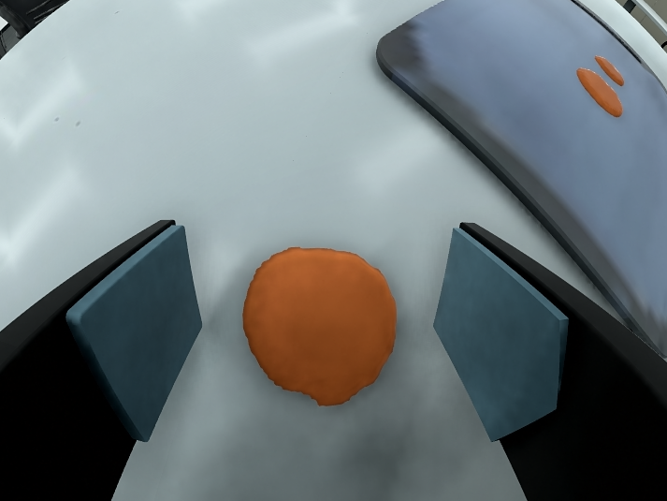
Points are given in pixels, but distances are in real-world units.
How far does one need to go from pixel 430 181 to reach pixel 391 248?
0.030 metres

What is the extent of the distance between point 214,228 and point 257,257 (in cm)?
1.7

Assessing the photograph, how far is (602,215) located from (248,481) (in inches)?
6.69

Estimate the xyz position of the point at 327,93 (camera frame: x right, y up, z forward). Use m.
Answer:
(-0.002, 0.063, 0.107)

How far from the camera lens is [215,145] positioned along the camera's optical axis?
3.87 inches

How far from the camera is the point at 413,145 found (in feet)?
0.336

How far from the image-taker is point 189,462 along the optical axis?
0.227 feet

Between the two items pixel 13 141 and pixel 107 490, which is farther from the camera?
pixel 13 141

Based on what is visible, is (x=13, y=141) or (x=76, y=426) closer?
(x=76, y=426)

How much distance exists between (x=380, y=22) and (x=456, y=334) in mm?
153

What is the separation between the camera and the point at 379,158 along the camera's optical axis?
0.100 meters

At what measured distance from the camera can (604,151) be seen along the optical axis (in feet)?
0.345

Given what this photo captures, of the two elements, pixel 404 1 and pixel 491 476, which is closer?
pixel 491 476

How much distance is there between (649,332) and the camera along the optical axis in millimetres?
80

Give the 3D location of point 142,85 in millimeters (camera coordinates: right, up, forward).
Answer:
(-91, 79, 107)

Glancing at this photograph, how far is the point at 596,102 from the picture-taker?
0.384ft

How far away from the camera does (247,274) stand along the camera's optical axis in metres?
0.087

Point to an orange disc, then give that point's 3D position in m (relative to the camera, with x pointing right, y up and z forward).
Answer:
[306,328], at (-0.007, -0.021, 0.079)
